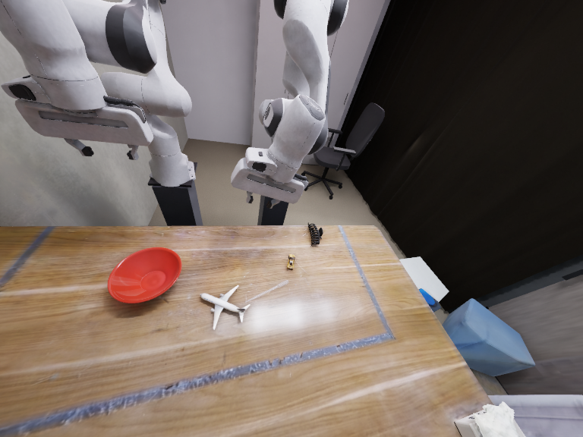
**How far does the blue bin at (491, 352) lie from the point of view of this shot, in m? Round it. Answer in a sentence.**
It's roughly 1.17 m from the lens.

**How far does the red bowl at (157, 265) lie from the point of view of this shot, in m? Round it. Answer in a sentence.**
It's roughly 0.55 m from the lens.

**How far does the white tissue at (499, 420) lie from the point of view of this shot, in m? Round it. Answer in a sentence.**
It's roughly 0.42 m from the lens.

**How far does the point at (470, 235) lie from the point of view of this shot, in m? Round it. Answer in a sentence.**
It's roughly 1.44 m from the lens.

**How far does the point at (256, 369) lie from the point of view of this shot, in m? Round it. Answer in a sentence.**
It's roughly 0.45 m from the lens.

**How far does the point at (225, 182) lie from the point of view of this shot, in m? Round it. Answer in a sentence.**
It's roughly 2.29 m from the lens.

